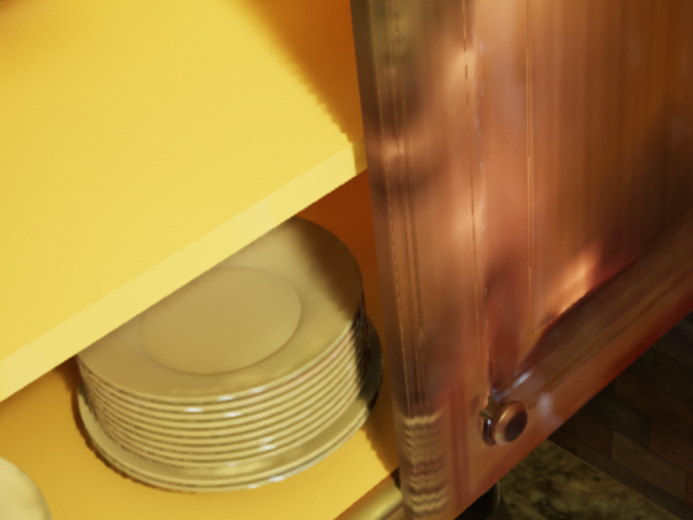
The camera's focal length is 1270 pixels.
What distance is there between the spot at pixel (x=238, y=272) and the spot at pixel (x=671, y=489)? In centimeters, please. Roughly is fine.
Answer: 76
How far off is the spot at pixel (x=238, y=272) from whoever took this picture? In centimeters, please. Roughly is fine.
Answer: 87
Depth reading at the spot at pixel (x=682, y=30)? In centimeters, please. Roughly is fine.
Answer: 78
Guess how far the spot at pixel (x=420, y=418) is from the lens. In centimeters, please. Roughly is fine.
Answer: 75
